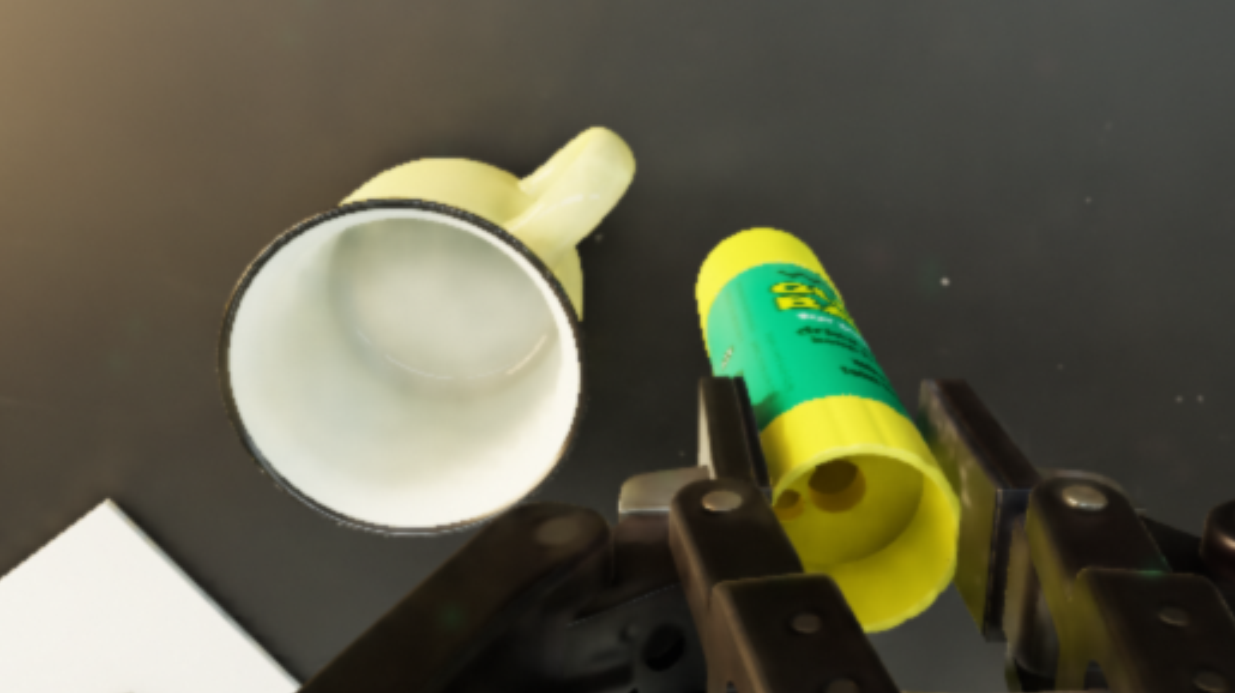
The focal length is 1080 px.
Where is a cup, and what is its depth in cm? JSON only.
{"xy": [452, 298], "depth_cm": 36.2}
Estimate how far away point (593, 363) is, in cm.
37.8
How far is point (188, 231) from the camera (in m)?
0.36
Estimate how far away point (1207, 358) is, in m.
0.39
